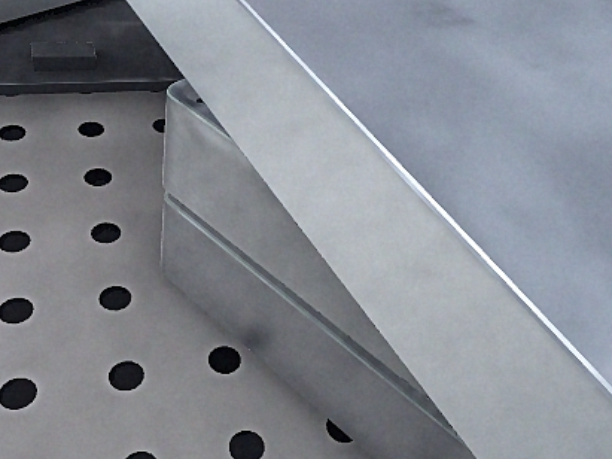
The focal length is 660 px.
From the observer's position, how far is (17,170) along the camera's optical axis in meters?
0.29

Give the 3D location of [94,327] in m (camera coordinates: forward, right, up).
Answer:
(0.245, -0.077, -0.036)

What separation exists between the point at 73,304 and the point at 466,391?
0.17 m

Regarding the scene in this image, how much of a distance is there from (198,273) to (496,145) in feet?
0.44

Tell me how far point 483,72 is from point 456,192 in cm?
5.0

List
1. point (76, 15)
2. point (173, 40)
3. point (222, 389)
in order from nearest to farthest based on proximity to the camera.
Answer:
point (173, 40) → point (222, 389) → point (76, 15)

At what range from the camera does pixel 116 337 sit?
0.798 feet

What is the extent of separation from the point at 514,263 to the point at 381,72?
61 millimetres

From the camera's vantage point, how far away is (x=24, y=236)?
27.3 centimetres

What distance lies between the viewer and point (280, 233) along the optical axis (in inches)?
8.03

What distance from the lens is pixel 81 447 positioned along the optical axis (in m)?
0.21

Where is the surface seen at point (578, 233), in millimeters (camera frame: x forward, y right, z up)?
(128, 53, -1)

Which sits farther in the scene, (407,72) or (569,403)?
(407,72)

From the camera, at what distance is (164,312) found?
0.26m

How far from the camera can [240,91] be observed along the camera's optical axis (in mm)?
182

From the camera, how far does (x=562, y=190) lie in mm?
137

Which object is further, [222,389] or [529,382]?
[222,389]
